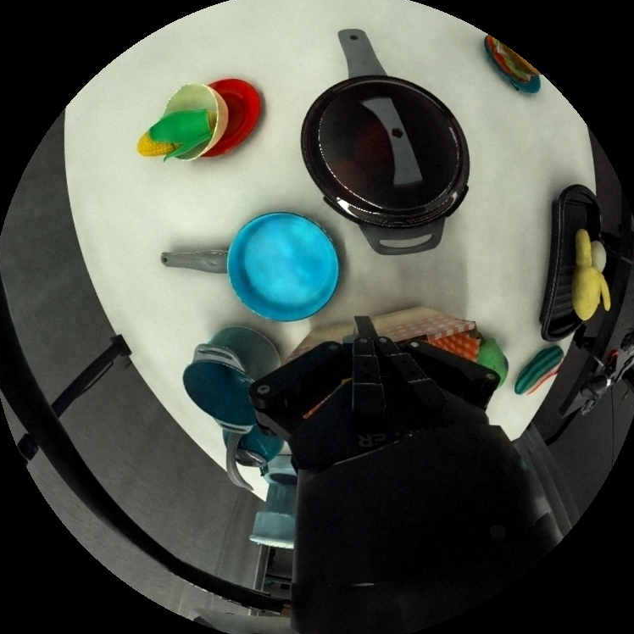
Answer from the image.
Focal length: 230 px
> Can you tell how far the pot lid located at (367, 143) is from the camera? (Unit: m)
The pot lid located at (367, 143) sits about 0.101 meters away.
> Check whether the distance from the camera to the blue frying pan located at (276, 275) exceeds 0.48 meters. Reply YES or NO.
NO.
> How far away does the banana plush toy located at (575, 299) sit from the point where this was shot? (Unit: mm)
Roughly 169 millimeters.
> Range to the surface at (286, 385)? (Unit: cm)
Estimated at 9.5 centimeters.
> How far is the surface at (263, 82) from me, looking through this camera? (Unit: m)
It's about 0.141 meters away.
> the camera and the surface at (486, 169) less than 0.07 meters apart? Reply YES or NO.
NO.
